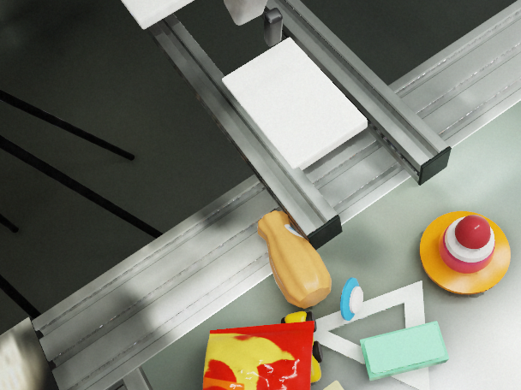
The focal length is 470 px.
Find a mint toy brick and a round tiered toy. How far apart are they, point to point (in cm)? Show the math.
Mint toy brick: at (405, 345), depth ≈ 32.2 cm
Round tiered toy: at (464, 245), depth ≈ 31.9 cm
Difference across the image ≈ 7.9 cm
Depth difference = 32.2 - 31.9 = 0.3 cm
Straight-line distance = √(difference across the image² + depth difference²) = √(7.9² + 0.3²) = 7.9 cm
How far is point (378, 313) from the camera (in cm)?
36.0
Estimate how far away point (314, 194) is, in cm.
37.3
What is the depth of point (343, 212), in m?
0.398
